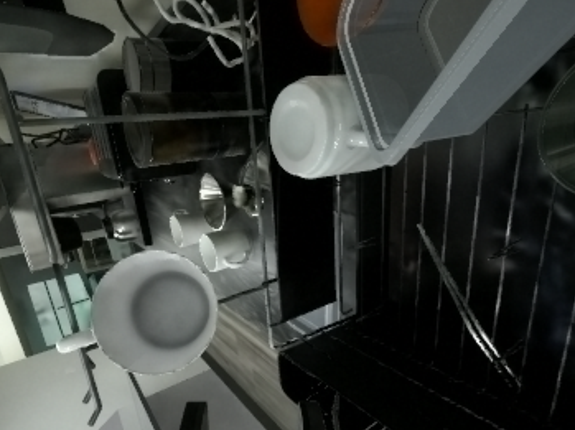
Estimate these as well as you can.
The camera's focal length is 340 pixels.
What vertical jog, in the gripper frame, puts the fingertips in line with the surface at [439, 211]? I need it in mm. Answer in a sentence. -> In the gripper's own frame, the vertical correction needed to align with the surface at [439, 211] is 41 millimetres up.
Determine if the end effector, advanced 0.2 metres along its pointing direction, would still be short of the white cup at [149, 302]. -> No.
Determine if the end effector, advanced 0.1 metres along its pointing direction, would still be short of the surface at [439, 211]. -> Yes.
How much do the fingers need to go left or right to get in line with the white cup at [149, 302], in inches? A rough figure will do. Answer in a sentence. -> In the left-right direction, the white cup at [149, 302] is displaced from the claw by 3 inches left.
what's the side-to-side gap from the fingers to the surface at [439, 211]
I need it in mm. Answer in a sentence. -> I need to move sideways to line up with the surface at [439, 211], and the move is 184 millimetres right.
